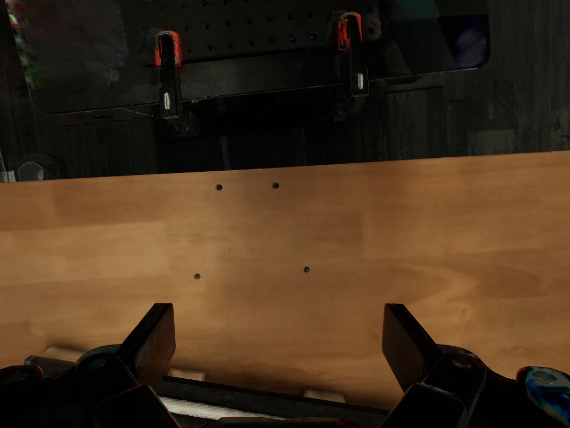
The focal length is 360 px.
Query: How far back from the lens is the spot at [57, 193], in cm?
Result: 48.7 cm
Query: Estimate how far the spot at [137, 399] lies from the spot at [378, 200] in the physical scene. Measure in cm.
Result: 48.1 cm
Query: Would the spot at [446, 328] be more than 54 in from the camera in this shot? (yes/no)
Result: no
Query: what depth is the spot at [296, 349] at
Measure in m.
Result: 0.537 m
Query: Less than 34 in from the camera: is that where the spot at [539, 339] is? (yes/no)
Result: yes
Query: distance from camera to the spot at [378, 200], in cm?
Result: 52.4 cm
